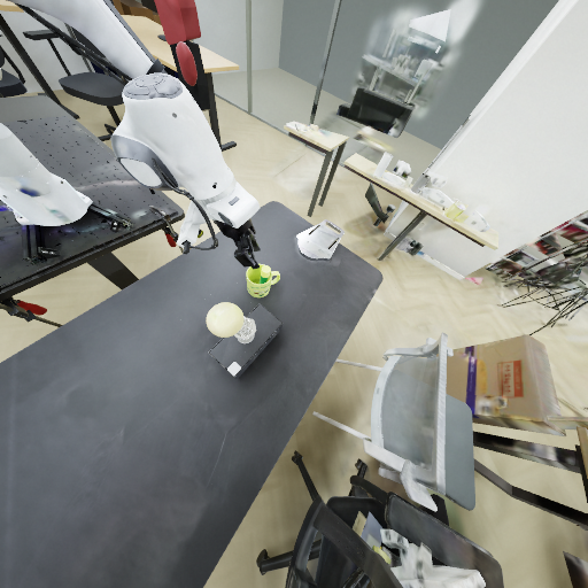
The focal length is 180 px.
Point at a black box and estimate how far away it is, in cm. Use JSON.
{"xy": [237, 353], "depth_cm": 48.6}
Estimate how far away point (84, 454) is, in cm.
39.8
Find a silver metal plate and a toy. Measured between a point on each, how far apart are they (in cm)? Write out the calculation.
Silver metal plate: pixel (316, 242), depth: about 82.8 cm
Toy: pixel (223, 323), depth: about 34.2 cm
Difference across the image: about 37.9 cm
Depth difference = 82.8 - 34.2 = 48.6 cm
Distance = sqrt(difference across the image^2 + depth difference^2) = sqrt(37.9^2 + 48.6^2) = 61.6 cm
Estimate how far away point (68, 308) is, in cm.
116.9
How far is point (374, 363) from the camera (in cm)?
139.5
